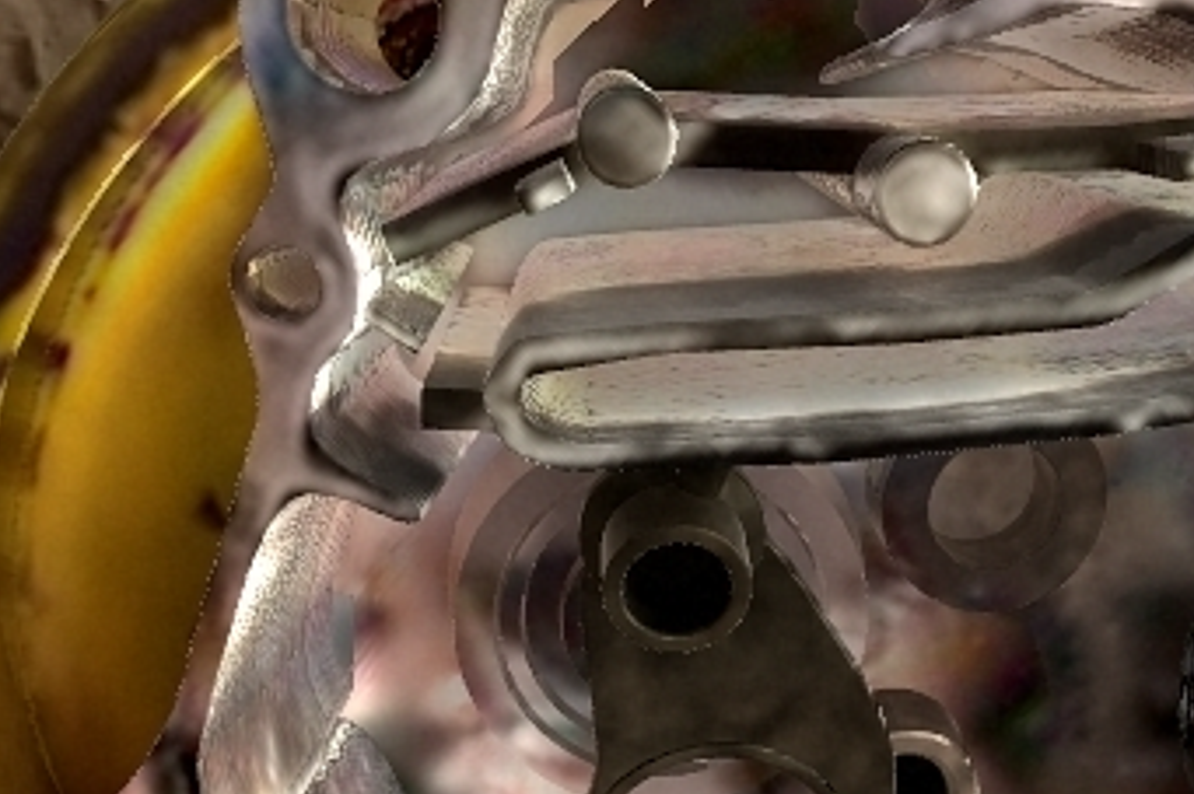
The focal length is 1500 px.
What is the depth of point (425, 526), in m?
0.184
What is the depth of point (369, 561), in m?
0.181
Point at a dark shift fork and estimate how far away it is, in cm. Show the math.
Location: (730, 676)
Edge pixels: (589, 671), (861, 671)
Apparent span = 861 - 589 = 272 px
Physical span ~ 3.1 cm
Distance from the camera = focal length * physical span / apparent span = 1500 * 3.1 / 272 = 17.1 cm
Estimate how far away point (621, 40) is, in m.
0.165
